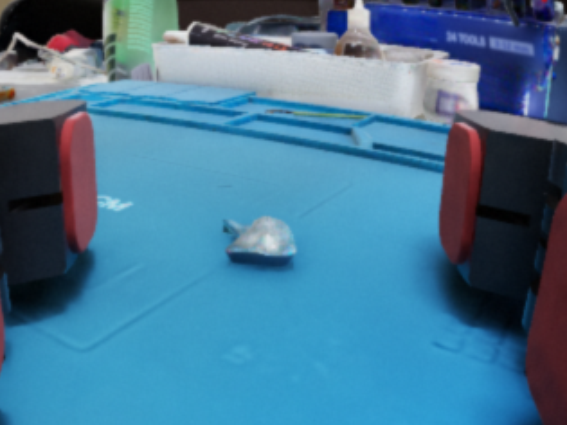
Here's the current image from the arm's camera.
Input: What depth would a depth sensor at the camera report for the small crumpled scrap at (254, 245)?
(A) 26.8 cm
(B) 16.4 cm
(C) 44.0 cm
(D) 10.0 cm
Output: (B) 16.4 cm
Input: Please compare pixel (51, 202) and pixel (222, 44) and say which is nearer to the camera.
(A) pixel (222, 44)
(B) pixel (51, 202)
Output: (B) pixel (51, 202)
Input: Could you tell me how far apart the small crumpled scrap at (254, 245) and pixel (51, 202) really are?
(A) 3.7 cm
(B) 5.8 cm
Output: (B) 5.8 cm
Input: Guess how far pixel (276, 370) is from the lens.
(A) 12.1 cm
(B) 7.2 cm
(C) 20.2 cm
Output: (A) 12.1 cm
Input: How far does pixel (170, 13) lie from the point of view of this shot?
(A) 109.2 cm
(B) 47.9 cm
(C) 72.3 cm
(D) 164.9 cm
Output: (B) 47.9 cm
Input: Between pixel (150, 74) and pixel (339, 377), which is nearer the lens?
(A) pixel (339, 377)
(B) pixel (150, 74)
Output: (A) pixel (339, 377)
Input: How far away does pixel (456, 180) sit from the point where this was shot?
(A) 14.4 cm
(B) 26.1 cm
Output: (A) 14.4 cm
